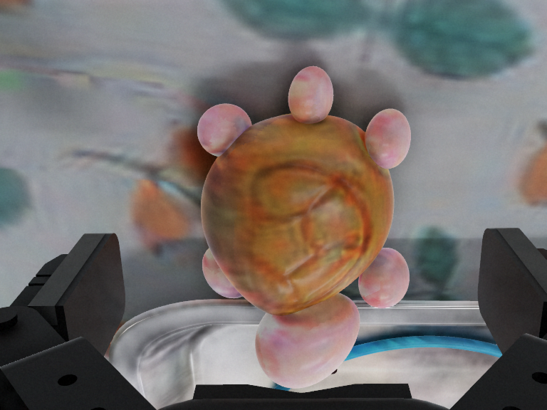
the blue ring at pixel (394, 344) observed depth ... 22.4 cm
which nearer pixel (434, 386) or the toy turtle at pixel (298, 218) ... The toy turtle at pixel (298, 218)
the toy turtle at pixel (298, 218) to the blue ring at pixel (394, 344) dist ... 9.4 cm
